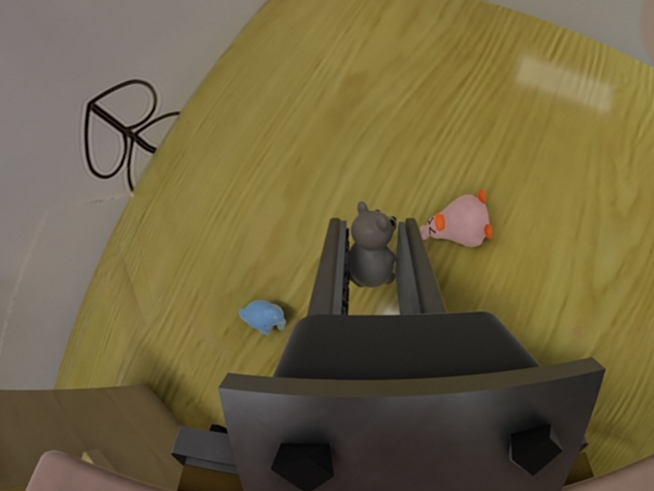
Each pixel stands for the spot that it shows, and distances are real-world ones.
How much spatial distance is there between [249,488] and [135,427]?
0.226m

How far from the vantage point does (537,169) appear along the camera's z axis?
17.9 cm

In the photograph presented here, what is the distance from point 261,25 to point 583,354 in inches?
13.90

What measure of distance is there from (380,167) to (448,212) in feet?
0.191

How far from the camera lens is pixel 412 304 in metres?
0.093

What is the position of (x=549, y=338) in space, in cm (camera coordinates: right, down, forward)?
(11.6, 5.2, 16.0)

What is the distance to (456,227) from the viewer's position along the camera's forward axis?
16.9 cm

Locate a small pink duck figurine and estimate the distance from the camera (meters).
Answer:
(463, 224), 0.166 meters

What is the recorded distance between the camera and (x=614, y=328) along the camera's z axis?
5.78 inches

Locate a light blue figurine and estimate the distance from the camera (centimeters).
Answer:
(256, 316), 19.0 centimeters

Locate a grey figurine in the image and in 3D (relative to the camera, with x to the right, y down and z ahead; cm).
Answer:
(371,274), at (1.6, 1.0, 12.7)

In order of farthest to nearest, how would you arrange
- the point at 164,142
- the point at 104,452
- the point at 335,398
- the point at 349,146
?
the point at 164,142, the point at 349,146, the point at 104,452, the point at 335,398

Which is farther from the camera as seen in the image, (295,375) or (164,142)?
(164,142)

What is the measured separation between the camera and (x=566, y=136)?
6.90 inches

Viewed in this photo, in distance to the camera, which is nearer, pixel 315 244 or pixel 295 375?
pixel 295 375

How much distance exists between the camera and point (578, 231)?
0.539 ft

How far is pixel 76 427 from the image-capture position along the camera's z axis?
0.501 feet

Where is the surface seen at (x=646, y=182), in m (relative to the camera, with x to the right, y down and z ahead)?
(0.192, -0.033, 0.152)

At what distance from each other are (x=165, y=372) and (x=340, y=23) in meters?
0.303

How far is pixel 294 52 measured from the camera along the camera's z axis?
25.8 cm
